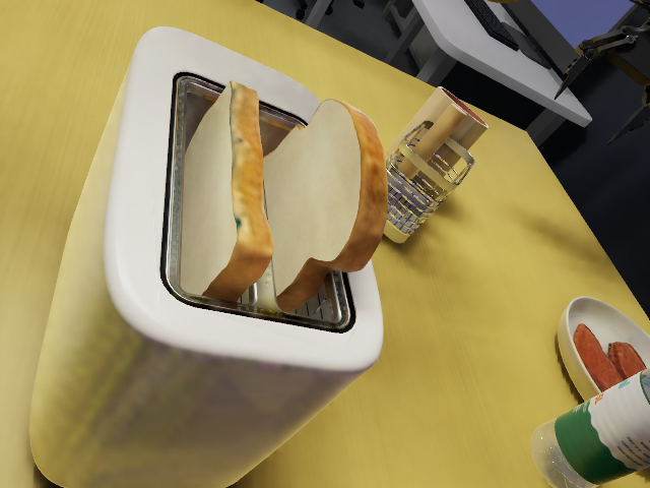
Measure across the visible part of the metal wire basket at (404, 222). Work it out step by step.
Physical size: about 7.6 cm
Opposite edges: (388, 156), (439, 205)
Apparent size = sqrt((439 - 388)^2 + (205 - 156)^2) = 71 px
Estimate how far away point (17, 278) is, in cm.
33.4
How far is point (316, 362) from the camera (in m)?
0.203
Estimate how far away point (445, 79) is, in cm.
230.1
